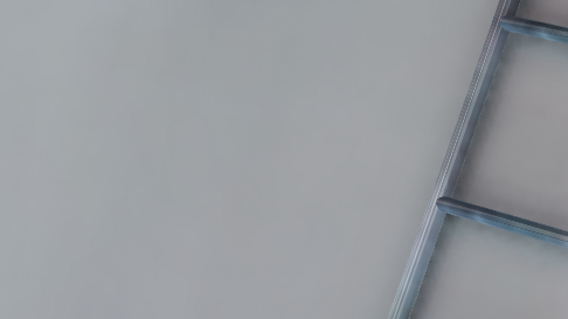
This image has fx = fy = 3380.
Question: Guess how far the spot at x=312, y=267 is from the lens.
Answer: 0.46 metres.

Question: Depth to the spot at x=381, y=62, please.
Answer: 0.46 metres.

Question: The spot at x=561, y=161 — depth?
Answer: 0.43 metres.

